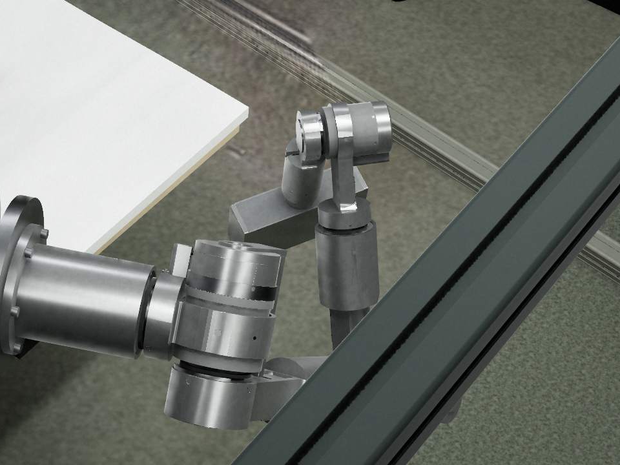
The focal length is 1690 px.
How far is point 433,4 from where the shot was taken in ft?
12.247

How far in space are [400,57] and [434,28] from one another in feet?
0.414

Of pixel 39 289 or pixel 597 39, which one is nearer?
pixel 39 289

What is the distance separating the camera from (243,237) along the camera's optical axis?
201.6 cm

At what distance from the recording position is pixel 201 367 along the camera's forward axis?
163.7 centimetres

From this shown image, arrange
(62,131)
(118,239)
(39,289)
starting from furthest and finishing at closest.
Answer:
(118,239), (62,131), (39,289)

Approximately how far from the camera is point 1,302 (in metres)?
1.598

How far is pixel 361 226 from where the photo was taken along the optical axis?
192.8cm

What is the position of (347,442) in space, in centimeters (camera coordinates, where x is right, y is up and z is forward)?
(1.6, -9.1, 72.9)

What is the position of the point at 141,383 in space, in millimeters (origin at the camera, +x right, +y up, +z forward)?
(-298, -269, 2997)

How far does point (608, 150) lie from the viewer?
0.860 metres

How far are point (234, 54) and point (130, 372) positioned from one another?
85.6 centimetres

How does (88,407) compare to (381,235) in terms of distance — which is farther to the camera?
(381,235)

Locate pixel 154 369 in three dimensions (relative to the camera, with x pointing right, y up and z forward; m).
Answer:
(-0.279, -0.245, 3.020)

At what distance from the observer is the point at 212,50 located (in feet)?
11.731

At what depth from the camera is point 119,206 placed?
2.401m

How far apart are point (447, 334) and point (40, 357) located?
2.316m

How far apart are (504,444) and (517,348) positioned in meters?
0.218

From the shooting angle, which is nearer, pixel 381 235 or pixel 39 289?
pixel 39 289

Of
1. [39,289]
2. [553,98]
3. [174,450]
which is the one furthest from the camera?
[553,98]

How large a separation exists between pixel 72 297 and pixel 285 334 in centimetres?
150.3

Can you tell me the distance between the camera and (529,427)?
3.005m

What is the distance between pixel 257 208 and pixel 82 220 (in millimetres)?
441
